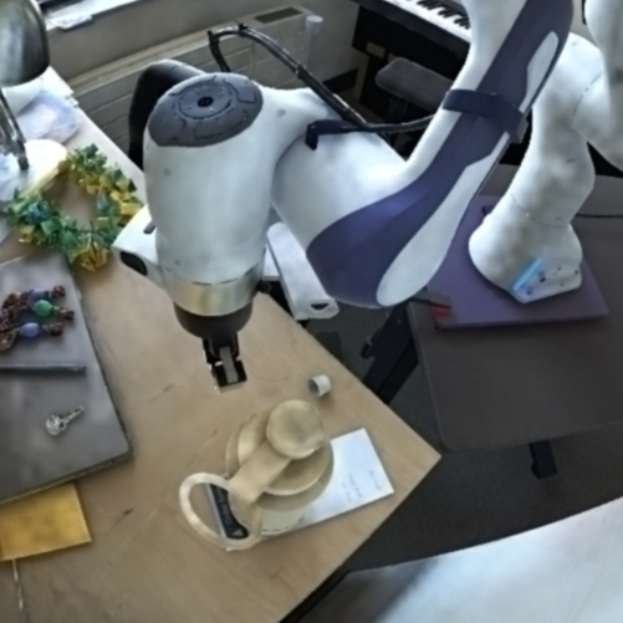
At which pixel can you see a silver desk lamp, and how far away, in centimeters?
(16, 47), 39.9 centimeters

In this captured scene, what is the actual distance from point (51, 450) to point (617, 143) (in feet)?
2.53

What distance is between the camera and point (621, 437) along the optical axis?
1.49 meters

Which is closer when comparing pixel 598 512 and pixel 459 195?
pixel 459 195

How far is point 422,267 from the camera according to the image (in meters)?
0.30

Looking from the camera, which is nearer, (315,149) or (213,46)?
(315,149)

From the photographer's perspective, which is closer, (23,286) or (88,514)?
(88,514)

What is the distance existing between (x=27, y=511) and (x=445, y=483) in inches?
45.45

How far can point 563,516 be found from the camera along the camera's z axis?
4.332ft

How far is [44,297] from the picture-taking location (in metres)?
0.62

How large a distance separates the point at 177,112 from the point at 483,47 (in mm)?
182

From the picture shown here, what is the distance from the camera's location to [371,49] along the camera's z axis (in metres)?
2.01

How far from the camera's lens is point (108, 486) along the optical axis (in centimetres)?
53.5

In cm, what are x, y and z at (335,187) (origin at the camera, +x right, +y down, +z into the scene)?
(1.5, -7.6, 29.6)

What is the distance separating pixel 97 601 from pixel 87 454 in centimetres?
17.8

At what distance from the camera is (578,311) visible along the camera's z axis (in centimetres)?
77.5

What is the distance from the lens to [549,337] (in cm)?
76.6

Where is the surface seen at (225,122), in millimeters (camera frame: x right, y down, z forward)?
(-48, -105, 257)
